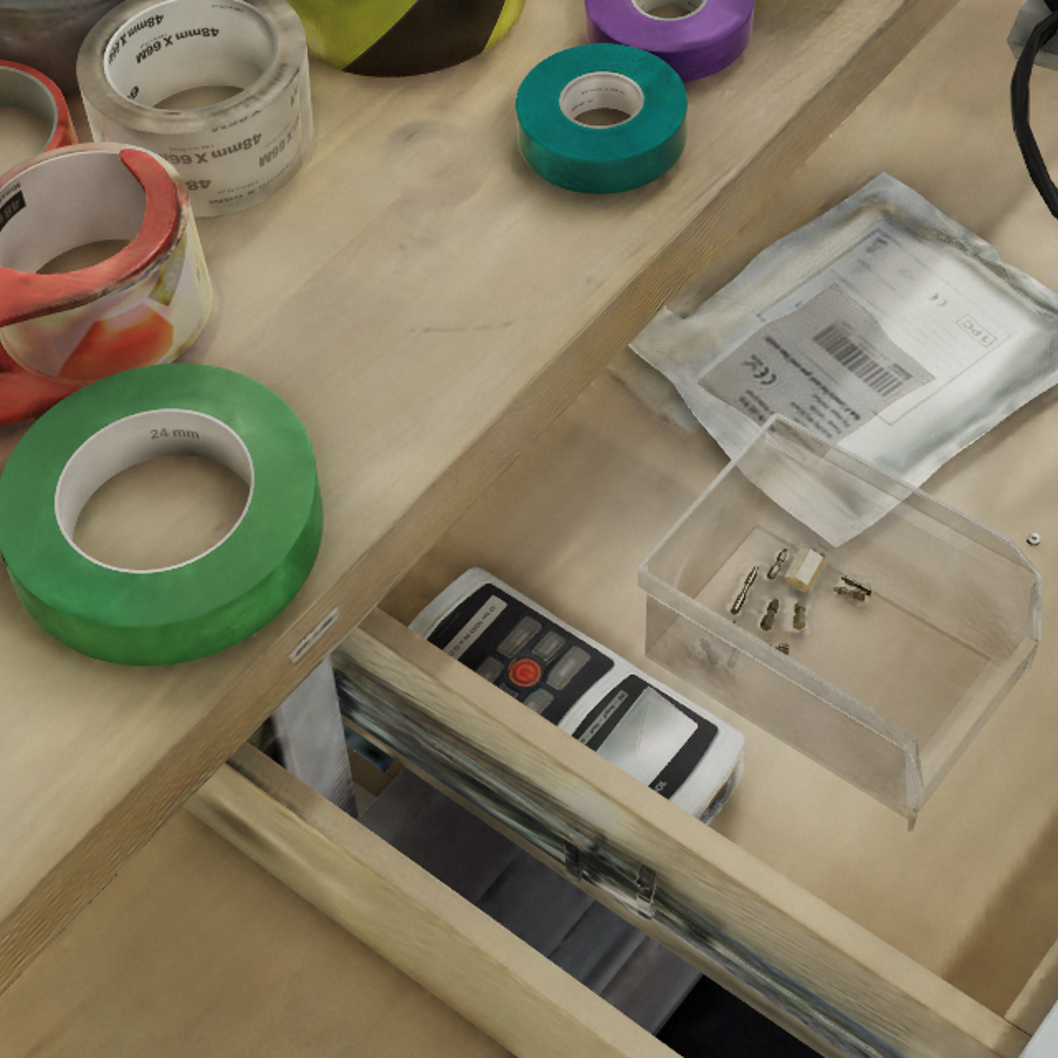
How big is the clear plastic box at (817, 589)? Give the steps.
Physical size ≈ 14.9 cm
Opposite edges: (690, 505), (996, 709)
Size in pixels = √((996 − 690)² + (709 − 505)²) = 368 px
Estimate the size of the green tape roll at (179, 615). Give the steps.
Physical size ≈ 11.7 cm
Opposite edges: (6, 566), (315, 463)
Size in pixels = √((315 − 6)² + (566 − 463)²) = 326 px
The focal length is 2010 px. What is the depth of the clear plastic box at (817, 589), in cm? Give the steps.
Depth = focal length × physical size / size in pixels = 2010 × 14.9 / 368 = 81.4 cm
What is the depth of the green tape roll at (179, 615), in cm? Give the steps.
Depth = focal length × physical size / size in pixels = 2010 × 11.7 / 326 = 72.1 cm
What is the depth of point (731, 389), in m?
0.95
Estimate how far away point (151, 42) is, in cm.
87.2
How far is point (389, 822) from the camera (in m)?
0.89
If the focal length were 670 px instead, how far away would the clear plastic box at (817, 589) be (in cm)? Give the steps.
Depth = focal length × physical size / size in pixels = 670 × 14.9 / 368 = 27.1 cm
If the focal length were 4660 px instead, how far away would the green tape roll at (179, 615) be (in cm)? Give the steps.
Depth = focal length × physical size / size in pixels = 4660 × 11.7 / 326 = 167.2 cm
